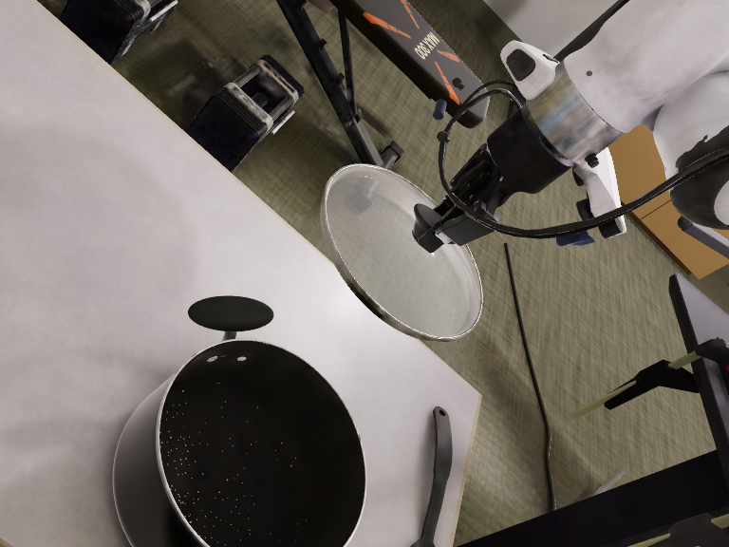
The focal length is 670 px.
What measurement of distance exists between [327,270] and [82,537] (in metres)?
0.504

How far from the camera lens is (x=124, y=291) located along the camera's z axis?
0.738 m

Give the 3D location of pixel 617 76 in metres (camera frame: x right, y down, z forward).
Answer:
(0.209, -0.163, 0.554)

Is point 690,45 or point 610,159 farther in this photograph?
point 610,159

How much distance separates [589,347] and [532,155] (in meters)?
1.966

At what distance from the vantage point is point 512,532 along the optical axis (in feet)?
3.709

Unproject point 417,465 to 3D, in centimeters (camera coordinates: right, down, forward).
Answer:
(7.0, 25.6, 89.1)

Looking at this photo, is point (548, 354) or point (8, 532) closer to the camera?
point (8, 532)

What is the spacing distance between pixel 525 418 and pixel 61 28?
153.6 centimetres

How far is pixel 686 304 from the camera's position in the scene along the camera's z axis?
3.243 ft

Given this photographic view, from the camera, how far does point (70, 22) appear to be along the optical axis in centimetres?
150.2

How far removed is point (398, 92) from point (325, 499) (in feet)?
6.623

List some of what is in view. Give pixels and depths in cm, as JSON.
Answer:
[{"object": "dumbbell", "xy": [229, 116], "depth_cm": 152.9}, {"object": "clear glass pot lid", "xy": [377, 234], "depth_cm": 70.3}, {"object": "black spoon", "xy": [443, 452], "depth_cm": 89.7}, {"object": "black pot", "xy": [233, 483], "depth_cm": 69.8}]

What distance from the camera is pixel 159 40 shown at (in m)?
1.741

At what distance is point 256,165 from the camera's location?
5.673ft

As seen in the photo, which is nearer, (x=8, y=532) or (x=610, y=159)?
(x=8, y=532)

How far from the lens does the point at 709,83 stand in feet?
1.844

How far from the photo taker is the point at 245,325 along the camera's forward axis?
27.01 inches
